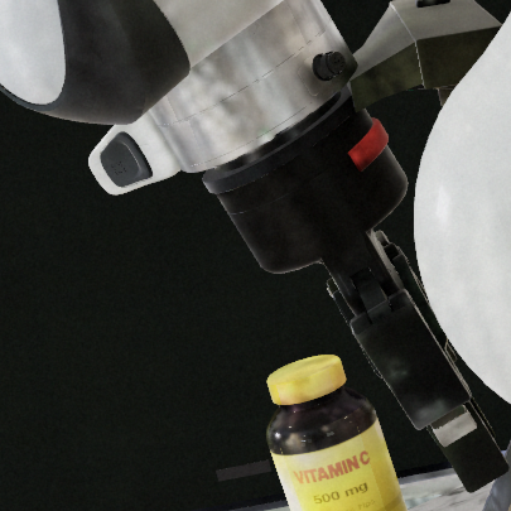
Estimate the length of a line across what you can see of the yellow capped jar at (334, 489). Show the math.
True span ≈ 7.8 cm
Edge pixels: (288, 505), (393, 469)
Span in pixels = √((393 - 288)² + (505 - 469)²) = 111 px
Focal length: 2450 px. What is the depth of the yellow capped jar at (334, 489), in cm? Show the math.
Depth = focal length × true span / span in pixels = 2450 × 7.8 / 111 = 172.2 cm
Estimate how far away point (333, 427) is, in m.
1.70
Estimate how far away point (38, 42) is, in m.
0.86
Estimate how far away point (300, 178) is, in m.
1.01
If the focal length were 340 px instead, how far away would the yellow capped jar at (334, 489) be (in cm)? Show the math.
Depth = focal length × true span / span in pixels = 340 × 7.8 / 111 = 23.9 cm
